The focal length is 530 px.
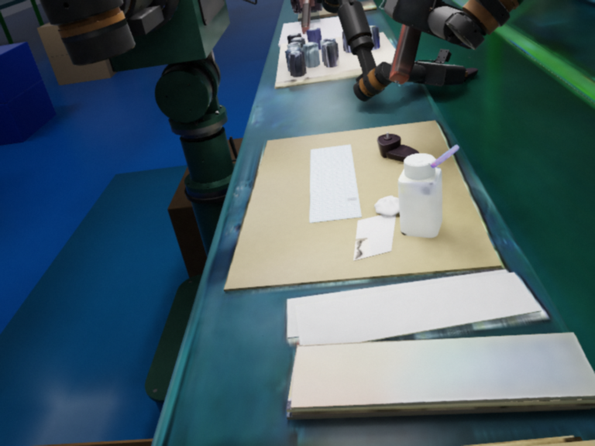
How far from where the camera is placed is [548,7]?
2.02 metres

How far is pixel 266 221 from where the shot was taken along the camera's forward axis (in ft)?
2.96

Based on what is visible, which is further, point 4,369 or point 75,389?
point 4,369

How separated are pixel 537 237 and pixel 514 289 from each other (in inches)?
5.97

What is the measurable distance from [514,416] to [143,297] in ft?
5.70

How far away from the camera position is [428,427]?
0.52 meters

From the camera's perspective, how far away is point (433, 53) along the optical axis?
1.68m

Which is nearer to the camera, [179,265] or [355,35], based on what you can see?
[355,35]

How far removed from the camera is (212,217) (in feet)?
3.98

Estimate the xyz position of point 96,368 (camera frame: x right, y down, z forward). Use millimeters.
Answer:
(-663, 482, 1754)

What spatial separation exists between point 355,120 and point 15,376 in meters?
1.42

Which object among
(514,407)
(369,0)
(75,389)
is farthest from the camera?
(369,0)

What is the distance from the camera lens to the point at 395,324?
642 mm

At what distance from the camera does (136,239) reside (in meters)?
2.45

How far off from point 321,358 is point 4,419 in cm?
146.0

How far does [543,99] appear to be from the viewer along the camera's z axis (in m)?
1.22

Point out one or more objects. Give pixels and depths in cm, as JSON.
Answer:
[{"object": "white label sheet", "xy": [335, 185], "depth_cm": 97.4}, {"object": "white bottle", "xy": [414, 207], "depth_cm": 76.8}, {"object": "tan cardboard sheet", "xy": [328, 246], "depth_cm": 81.0}]

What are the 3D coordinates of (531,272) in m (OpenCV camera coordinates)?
(0.307, 0.064, 0.696)
